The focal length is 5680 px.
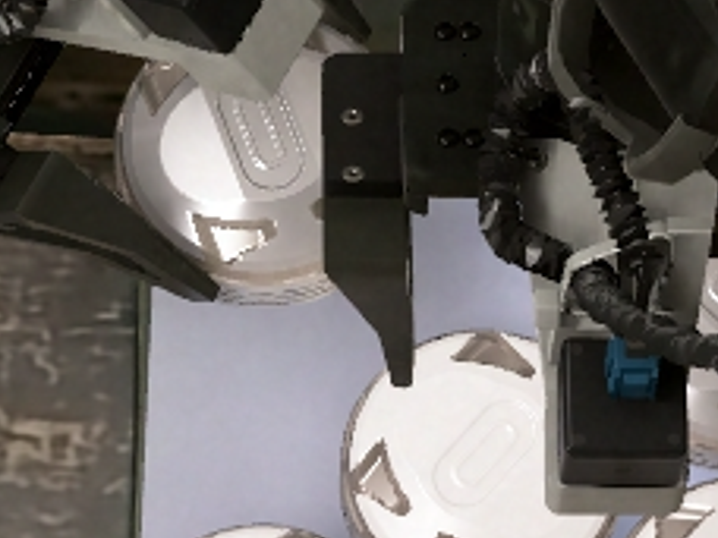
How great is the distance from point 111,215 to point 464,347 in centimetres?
14.6

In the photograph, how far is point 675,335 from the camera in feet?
4.122

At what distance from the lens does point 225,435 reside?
1679 millimetres

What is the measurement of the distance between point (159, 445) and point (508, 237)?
0.370 m

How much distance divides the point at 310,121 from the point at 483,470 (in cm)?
12.3

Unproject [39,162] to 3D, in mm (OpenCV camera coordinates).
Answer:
(-86, -29, 1529)

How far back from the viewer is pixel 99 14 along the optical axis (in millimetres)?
1502

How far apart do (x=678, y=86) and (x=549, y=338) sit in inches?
4.06

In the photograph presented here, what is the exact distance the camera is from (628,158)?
4.198ft

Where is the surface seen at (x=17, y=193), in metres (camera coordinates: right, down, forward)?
(-0.092, -0.020, 1.529)

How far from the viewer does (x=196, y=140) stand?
5.170 ft

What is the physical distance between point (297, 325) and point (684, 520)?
0.445 feet

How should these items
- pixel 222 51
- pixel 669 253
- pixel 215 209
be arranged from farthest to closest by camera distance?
pixel 215 209 > pixel 222 51 > pixel 669 253

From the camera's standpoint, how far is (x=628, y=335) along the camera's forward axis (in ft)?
4.168

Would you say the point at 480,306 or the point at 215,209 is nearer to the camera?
the point at 215,209

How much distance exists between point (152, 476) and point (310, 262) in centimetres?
12.8

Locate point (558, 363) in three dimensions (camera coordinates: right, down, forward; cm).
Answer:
(4.7, 2.2, 132.8)

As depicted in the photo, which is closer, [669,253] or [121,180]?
[669,253]

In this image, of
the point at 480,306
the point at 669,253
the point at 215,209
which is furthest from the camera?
the point at 480,306

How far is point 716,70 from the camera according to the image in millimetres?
1247

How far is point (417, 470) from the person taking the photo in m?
1.630

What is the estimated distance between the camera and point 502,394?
1637 mm

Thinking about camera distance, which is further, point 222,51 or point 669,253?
point 222,51
